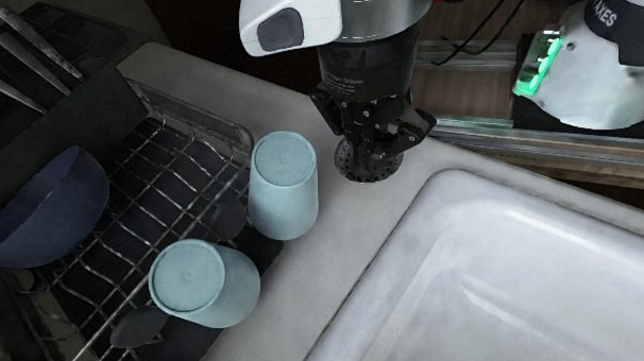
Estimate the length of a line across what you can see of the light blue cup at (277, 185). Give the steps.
True size ~ 6.3 cm
Edges: (250, 185), (317, 185)
Apparent size = 317 - 250 = 67 px
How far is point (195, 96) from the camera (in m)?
0.596
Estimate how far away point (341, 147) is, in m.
0.361
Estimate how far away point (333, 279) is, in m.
0.338
